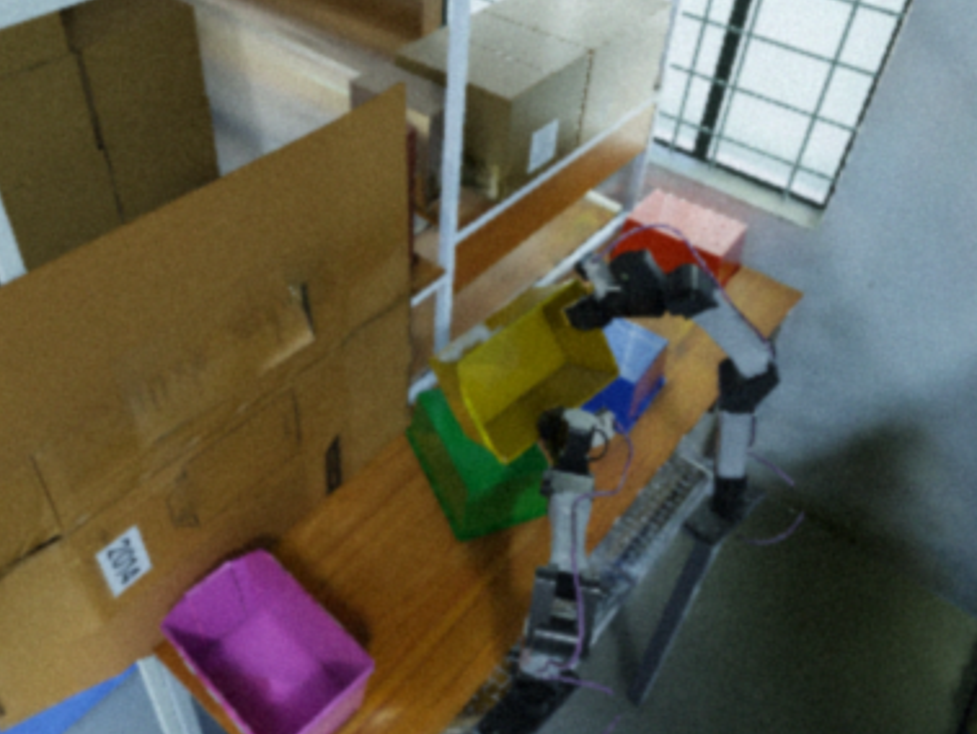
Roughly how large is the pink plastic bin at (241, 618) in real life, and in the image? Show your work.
Actual span ~ 34.1 cm
Edge pixels: (199, 582), (336, 728)
Span in the image = sqrt((336 - 199)**2 + (728 - 582)**2) = 200 px
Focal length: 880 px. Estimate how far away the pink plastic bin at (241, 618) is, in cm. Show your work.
Depth = focal length * actual span / span in the image = 880 * 34.1 / 200 = 150.0 cm
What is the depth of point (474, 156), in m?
1.895
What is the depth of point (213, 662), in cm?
159.5
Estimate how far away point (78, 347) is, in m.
1.182
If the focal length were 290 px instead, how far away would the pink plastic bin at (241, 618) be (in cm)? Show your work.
Depth = focal length * actual span / span in the image = 290 * 34.1 / 200 = 49.4 cm
